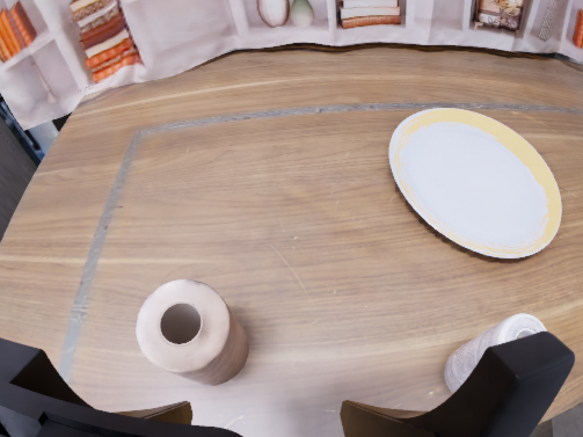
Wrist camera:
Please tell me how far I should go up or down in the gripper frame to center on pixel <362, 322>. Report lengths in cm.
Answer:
down: 4.2
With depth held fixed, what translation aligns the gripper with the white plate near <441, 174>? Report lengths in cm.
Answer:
right: 22.4 and up: 8.0
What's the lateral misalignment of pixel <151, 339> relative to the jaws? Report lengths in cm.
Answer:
left: 8.1
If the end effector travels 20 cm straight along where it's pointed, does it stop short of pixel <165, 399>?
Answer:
no
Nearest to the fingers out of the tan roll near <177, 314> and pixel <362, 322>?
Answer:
tan roll near <177, 314>
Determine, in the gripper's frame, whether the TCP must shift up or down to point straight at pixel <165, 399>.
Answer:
down
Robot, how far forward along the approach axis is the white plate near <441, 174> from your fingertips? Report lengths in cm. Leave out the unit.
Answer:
25.9
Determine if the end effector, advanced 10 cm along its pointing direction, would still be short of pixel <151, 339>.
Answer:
no
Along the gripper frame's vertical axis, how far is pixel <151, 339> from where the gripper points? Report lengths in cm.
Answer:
down: 1.1
